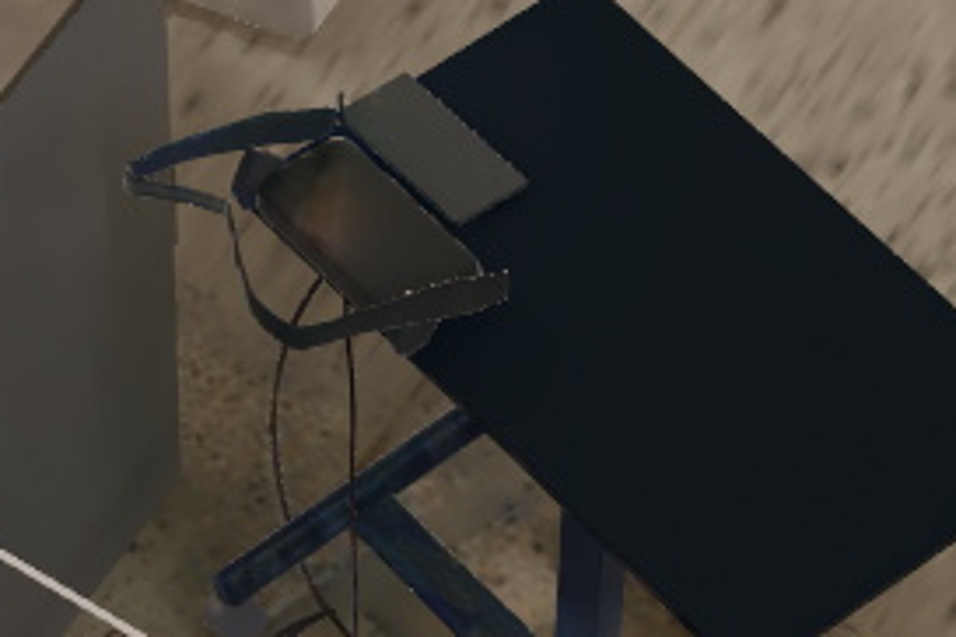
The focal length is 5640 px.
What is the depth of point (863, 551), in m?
4.340
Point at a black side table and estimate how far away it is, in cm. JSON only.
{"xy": [660, 418], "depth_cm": 442.5}
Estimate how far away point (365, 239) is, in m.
4.476
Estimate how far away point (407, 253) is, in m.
4.468
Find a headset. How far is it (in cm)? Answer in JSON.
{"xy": [418, 288], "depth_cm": 444.4}
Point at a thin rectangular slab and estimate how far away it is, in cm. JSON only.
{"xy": [414, 131], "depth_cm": 460.3}
